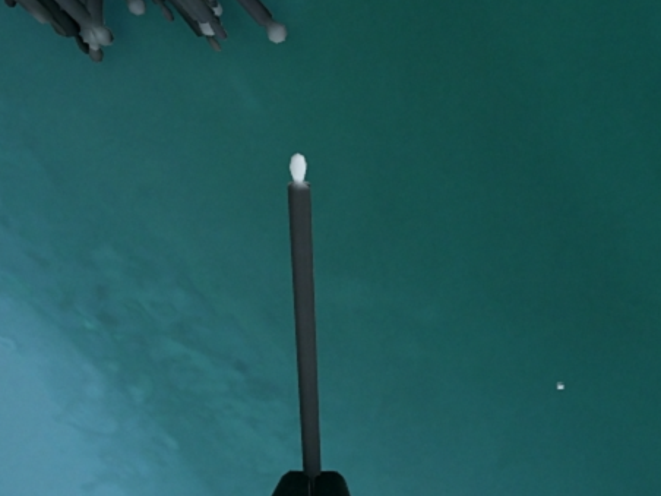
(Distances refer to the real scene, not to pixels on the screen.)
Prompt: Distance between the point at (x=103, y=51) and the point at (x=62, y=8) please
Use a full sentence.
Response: A string stretched from the point at (x=103, y=51) to the point at (x=62, y=8) would measure 0.7 centimetres.

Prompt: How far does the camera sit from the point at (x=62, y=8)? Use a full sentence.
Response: From where the picture was taken, the point at (x=62, y=8) is about 10.9 centimetres away.

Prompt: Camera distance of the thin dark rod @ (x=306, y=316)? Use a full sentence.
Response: The depth of the thin dark rod @ (x=306, y=316) is 8.7 centimetres.

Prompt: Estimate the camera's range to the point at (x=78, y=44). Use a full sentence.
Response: In this image, the depth of the point at (x=78, y=44) is roughly 11.2 centimetres.

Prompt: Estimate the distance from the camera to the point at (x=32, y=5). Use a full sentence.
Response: The point at (x=32, y=5) appears at a camera distance of 10.8 centimetres.

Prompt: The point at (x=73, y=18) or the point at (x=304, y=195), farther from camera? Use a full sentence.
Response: From the camera's viewpoint, the farther of the point at (x=73, y=18) and the point at (x=304, y=195) is the point at (x=73, y=18).

